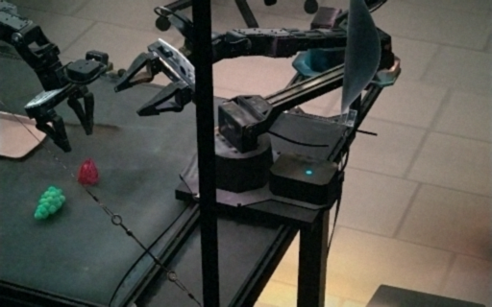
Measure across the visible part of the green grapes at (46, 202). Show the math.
True size ≈ 3.7 cm
Edges: (41, 197), (55, 211)
Size in pixels = √((55 - 41)² + (211 - 197)²) = 20 px
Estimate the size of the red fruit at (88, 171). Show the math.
True size ≈ 5.2 cm
Edges: (88, 158), (88, 185)
Size in pixels = 185 - 158 = 27 px
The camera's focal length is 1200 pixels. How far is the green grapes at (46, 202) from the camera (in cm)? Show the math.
Depth = focal length · true size / size in pixels = 1200 · 3.7 / 20 = 222.0 cm
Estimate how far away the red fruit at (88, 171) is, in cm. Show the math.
Depth = focal length · true size / size in pixels = 1200 · 5.2 / 27 = 231.1 cm
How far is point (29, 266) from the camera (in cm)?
209.0
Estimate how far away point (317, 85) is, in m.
2.260
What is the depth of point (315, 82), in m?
2.259
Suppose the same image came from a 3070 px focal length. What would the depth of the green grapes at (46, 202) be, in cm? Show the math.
Depth = focal length · true size / size in pixels = 3070 · 3.7 / 20 = 568.0 cm
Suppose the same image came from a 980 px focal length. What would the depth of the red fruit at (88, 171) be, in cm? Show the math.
Depth = focal length · true size / size in pixels = 980 · 5.2 / 27 = 188.7 cm
